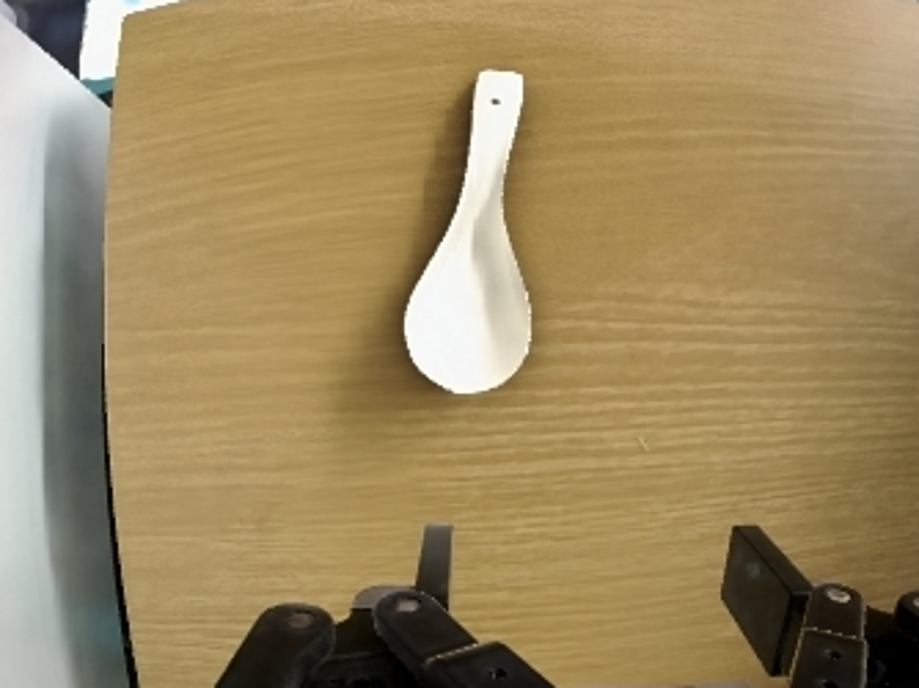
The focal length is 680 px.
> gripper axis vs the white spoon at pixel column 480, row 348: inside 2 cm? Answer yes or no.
no
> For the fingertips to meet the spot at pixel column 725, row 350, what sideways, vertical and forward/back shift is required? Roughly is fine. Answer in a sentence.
In gripper coordinates, the offset from the fingertips to the spot at pixel column 725, row 350 is 7 cm to the right, 4 cm up and 10 cm forward.
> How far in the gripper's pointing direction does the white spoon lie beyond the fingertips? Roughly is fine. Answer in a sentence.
The axial distance from the jaws to the white spoon is 9 cm.
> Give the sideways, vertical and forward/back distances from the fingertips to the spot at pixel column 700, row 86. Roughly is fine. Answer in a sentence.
Measured from the fingertips in the gripper frame, the spot at pixel column 700, row 86 lies 7 cm to the right, 15 cm up and 13 cm forward.
